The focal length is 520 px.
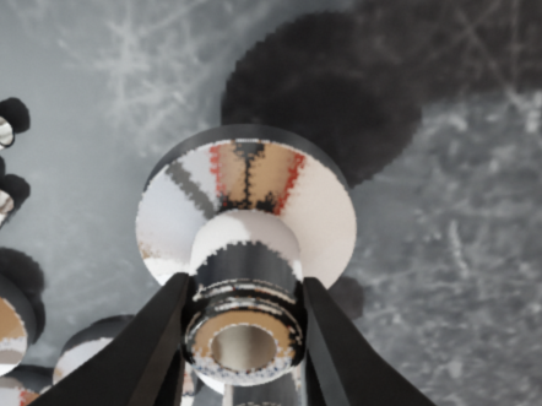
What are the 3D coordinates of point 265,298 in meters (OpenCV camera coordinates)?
(-0.001, 0.018, 0.100)

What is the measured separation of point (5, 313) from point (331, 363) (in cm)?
15.2

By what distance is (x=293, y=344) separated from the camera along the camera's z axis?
10.4 centimetres

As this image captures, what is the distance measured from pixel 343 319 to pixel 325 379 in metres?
0.012

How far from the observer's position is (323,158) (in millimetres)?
125

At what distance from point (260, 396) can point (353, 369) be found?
0.103 meters

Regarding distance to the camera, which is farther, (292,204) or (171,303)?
(292,204)

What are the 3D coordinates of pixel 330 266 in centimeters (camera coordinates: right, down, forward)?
(1.5, 1.6, 13.7)

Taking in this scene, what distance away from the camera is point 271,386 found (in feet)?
0.579

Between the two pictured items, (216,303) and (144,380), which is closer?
(144,380)

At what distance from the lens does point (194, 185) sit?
0.397ft

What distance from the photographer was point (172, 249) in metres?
0.130

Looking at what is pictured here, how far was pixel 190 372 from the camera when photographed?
0.692ft

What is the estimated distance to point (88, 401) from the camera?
0.067 metres

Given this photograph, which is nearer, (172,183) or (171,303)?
(171,303)

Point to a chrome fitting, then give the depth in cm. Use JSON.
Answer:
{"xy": [211, 211], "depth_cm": 12.2}

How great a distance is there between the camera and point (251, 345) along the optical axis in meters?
0.113

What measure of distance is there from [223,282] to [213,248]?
13 mm
